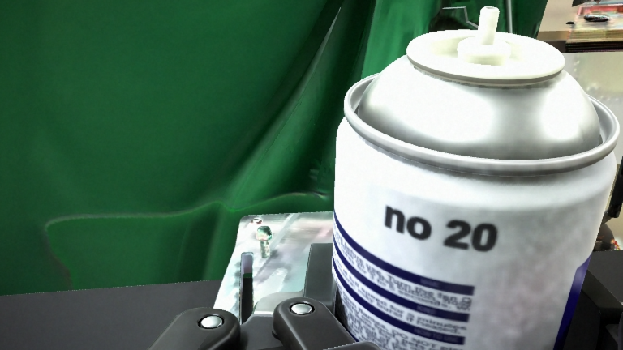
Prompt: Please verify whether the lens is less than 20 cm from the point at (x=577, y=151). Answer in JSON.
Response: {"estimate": true}

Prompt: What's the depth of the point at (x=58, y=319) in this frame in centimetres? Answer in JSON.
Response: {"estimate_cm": 43.2}

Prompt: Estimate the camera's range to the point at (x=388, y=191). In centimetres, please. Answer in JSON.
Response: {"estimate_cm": 10.8}

